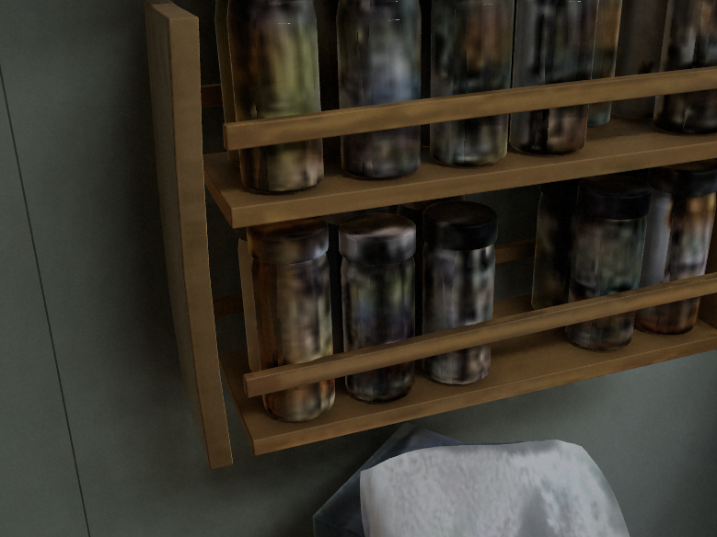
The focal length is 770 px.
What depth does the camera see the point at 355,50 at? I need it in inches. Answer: 14
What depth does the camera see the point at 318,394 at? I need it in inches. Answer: 16
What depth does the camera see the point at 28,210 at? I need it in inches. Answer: 16
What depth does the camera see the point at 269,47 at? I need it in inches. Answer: 13
